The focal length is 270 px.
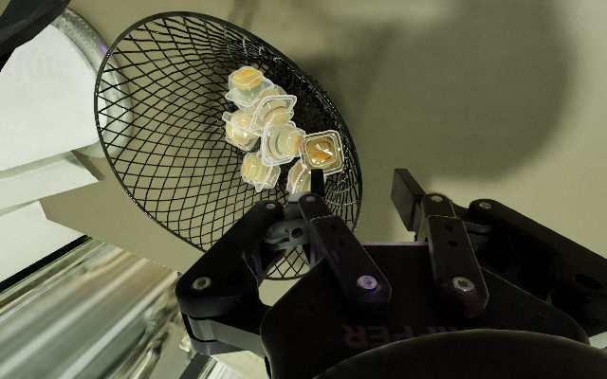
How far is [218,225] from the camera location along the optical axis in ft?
1.181

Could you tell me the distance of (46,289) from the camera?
501 mm

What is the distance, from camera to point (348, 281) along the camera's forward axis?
0.241 feet

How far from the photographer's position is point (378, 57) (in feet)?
0.697

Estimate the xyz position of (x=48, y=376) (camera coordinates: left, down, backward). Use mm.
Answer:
(511, 376, -535)

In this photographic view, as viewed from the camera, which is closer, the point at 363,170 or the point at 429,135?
the point at 429,135

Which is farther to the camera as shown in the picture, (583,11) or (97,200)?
(97,200)

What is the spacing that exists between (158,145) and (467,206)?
1.138 ft

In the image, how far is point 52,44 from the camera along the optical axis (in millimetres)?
264

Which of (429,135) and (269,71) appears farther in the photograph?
(269,71)

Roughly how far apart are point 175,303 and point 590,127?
1043mm

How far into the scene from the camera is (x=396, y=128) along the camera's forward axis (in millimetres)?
231

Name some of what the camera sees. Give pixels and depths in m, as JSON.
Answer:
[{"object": "black basket", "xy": [344, 129], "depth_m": 0.137}, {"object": "packaged food", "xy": [281, 142], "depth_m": 0.233}]

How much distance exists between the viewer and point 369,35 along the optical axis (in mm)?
208

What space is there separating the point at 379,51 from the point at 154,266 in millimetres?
787

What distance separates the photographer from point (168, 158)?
0.336 metres

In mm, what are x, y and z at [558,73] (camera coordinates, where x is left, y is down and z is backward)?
(-174, -79, -182)
